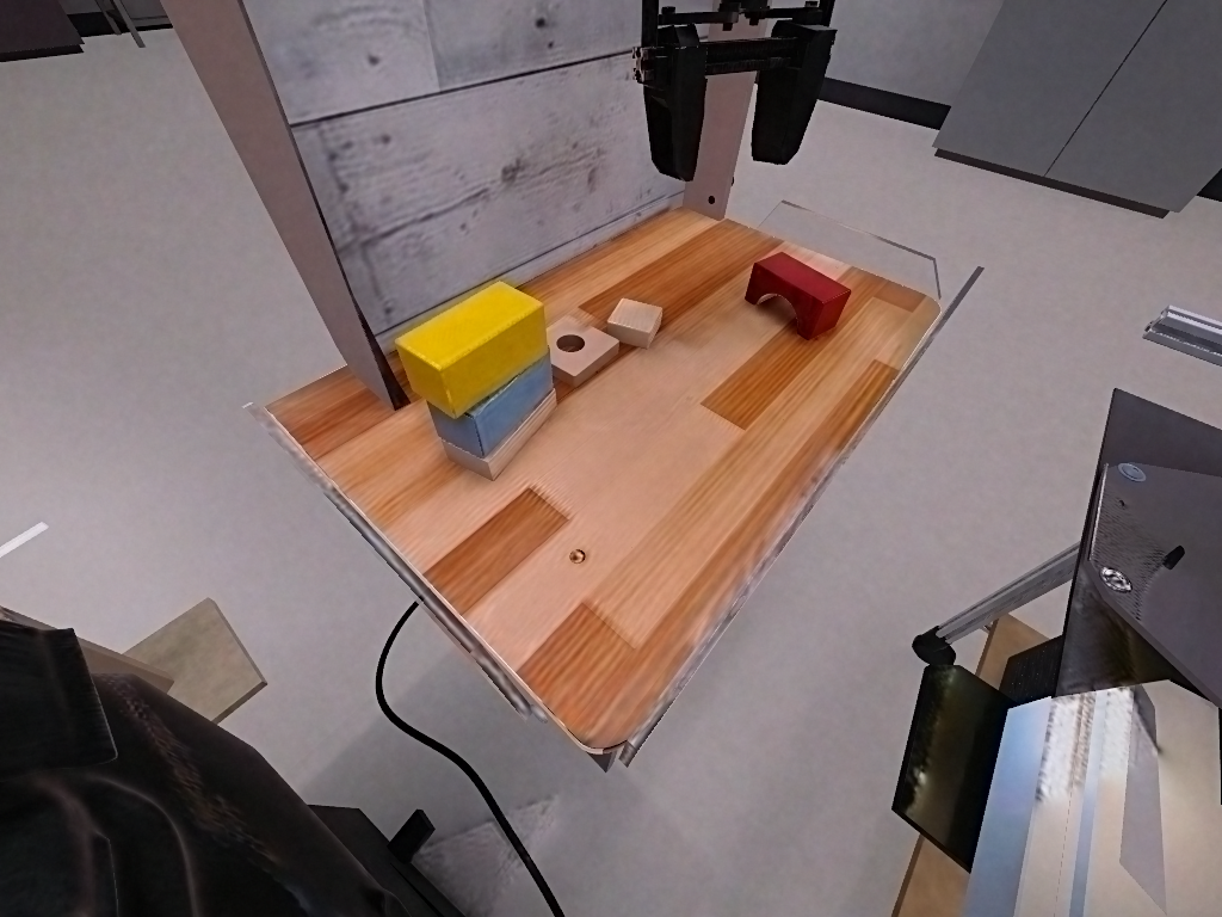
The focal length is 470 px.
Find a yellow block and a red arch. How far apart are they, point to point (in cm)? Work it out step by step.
Yellow block: at (510, 326), depth ≈ 19.8 cm
Red arch: at (812, 285), depth ≈ 30.9 cm
Difference across the image ≈ 18.5 cm
Depth difference = 30.9 - 19.8 = 11.1 cm
Distance = sqrt(difference across the image^2 + depth difference^2) = sqrt(18.5^2 + 11.1^2) = 21.6 cm
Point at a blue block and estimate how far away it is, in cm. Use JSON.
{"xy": [513, 394], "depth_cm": 22.4}
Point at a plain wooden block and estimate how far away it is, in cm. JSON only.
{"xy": [530, 423], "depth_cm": 24.7}
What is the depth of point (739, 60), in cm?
20.6
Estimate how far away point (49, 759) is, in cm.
13.4
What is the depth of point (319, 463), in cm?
23.9
